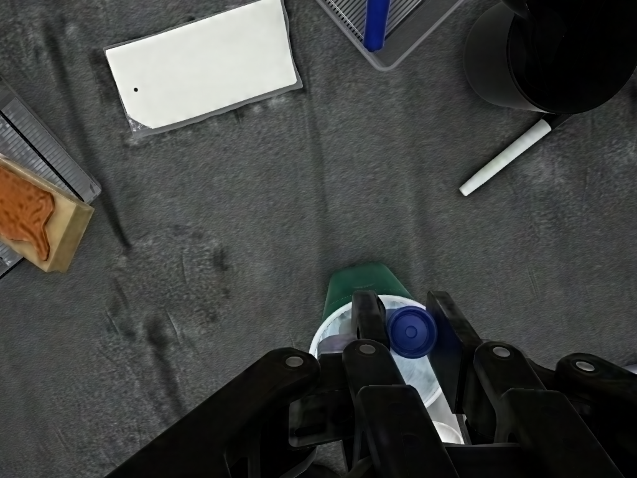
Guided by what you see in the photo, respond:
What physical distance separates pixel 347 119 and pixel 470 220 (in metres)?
0.14

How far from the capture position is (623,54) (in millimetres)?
314

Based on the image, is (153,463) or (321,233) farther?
(321,233)

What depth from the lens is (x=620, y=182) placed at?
0.43 metres

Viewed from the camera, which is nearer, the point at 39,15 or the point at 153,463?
the point at 153,463

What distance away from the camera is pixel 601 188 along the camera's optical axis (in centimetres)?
43.2

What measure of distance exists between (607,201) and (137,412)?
47.6 cm

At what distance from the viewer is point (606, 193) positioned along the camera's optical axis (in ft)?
1.42

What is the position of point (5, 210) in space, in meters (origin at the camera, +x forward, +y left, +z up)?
(0.362, 0.225, 0.021)

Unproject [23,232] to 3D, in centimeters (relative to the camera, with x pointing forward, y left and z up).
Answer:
(35.5, 20.9, 0.5)

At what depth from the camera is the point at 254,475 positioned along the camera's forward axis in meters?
0.10

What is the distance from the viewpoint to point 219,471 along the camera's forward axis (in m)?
0.08

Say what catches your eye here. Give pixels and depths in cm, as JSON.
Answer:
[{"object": "tan rectangular block", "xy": [28, 223], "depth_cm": 35.4}, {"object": "white flat rectangle", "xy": [233, 49], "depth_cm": 38.4}]

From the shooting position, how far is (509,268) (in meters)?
0.45

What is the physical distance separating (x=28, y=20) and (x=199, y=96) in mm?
141

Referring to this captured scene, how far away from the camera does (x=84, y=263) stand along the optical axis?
1.457 feet

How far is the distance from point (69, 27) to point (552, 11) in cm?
36.1

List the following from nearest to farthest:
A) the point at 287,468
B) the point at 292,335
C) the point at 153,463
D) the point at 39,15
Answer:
the point at 153,463
the point at 287,468
the point at 39,15
the point at 292,335
